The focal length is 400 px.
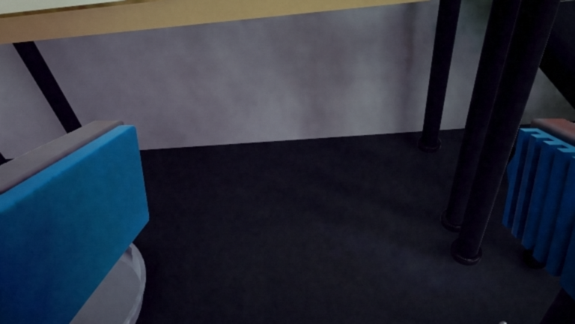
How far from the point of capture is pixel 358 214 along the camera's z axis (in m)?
1.081

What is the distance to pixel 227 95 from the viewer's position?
1.244 m

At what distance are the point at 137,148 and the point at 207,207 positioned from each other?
3.649ft

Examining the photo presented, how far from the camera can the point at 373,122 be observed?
1290 mm

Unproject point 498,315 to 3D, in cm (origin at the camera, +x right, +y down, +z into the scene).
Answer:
(43.8, 31.8, 83.9)

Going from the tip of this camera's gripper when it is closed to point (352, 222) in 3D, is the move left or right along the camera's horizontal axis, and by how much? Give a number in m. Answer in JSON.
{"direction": "right", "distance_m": 0.164}

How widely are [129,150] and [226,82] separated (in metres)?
1.170

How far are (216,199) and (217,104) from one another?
0.985 feet

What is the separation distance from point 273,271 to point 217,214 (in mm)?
257

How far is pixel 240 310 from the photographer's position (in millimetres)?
915

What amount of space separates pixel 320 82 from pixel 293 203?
14.49 inches

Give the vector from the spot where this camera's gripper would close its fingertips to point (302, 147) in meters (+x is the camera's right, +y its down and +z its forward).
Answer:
(0.043, -0.050, 1.233)

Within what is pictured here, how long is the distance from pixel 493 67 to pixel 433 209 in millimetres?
459

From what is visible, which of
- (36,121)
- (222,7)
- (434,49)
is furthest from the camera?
(36,121)

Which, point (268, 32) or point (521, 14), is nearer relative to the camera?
point (521, 14)

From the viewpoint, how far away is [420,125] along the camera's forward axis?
1.291 metres

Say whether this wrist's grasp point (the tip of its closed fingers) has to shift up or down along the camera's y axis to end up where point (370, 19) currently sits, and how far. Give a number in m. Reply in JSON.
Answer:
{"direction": "up", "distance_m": 0.378}

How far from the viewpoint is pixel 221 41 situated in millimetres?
1125

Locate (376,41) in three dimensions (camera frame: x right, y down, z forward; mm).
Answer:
(245, -329, 1107)

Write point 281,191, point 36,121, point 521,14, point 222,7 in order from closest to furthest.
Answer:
point 222,7
point 521,14
point 281,191
point 36,121

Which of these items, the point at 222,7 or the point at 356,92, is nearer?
the point at 222,7

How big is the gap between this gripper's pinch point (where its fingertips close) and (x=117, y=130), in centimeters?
4.1

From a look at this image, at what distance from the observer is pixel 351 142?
4.277 feet

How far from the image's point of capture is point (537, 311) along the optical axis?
2.741ft

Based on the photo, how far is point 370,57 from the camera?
1.139 m

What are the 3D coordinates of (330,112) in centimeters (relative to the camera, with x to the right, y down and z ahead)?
(13.6, -15.4, 127.1)
